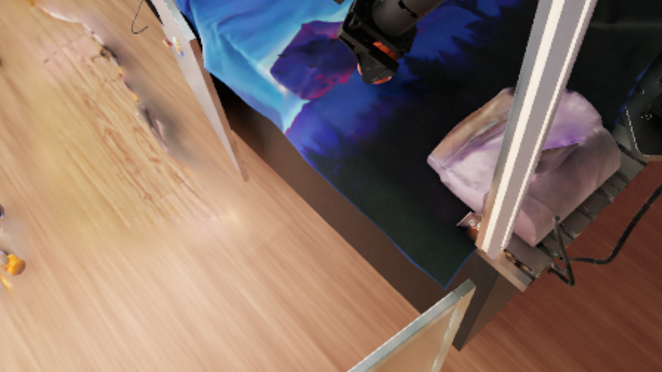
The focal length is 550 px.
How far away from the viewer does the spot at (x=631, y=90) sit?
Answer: 79.3 cm
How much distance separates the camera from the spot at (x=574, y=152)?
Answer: 67.1 cm
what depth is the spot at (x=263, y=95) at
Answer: 90.3 cm
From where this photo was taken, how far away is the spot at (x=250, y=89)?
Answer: 91.9 cm
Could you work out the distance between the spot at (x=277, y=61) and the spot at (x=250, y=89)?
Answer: 6.6 cm
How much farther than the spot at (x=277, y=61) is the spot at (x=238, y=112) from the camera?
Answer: 57.1 cm
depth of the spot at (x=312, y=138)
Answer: 84.6 cm
